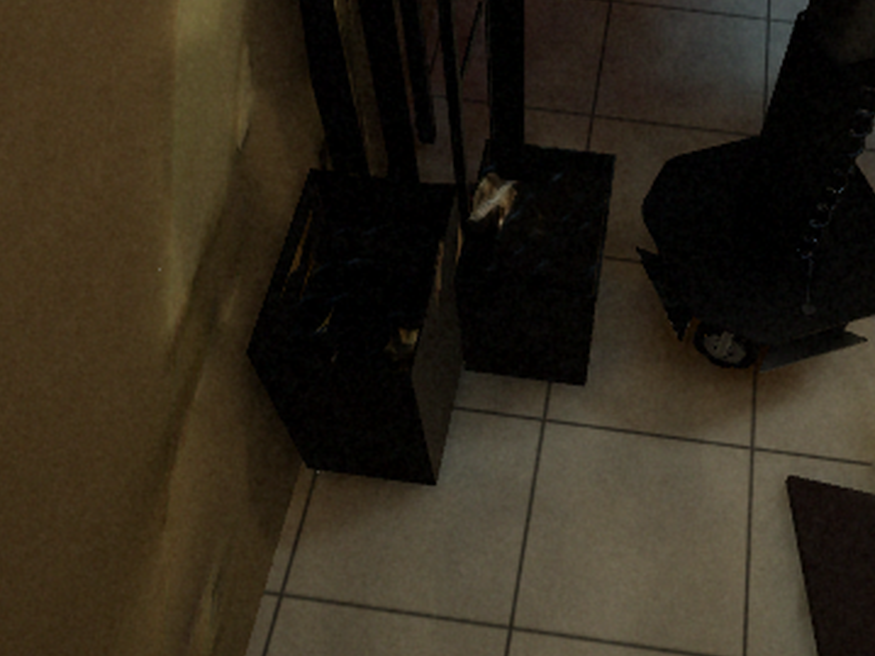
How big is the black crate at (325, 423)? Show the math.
True span ≈ 61.8 cm
Edge pixels: (338, 472), (379, 178)
Span in pixels = √((379 − 338)² + (472 − 178)²) = 297 px
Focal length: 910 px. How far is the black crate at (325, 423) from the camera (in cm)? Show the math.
Distance = focal length × true span / span in pixels = 910 × 61.8 / 297 = 189.4 cm
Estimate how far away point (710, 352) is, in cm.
206.1
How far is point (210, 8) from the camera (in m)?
1.274
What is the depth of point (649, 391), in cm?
207.9
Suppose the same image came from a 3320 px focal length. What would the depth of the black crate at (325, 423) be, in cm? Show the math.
Distance = focal length × true span / span in pixels = 3320 × 61.8 / 297 = 690.8 cm
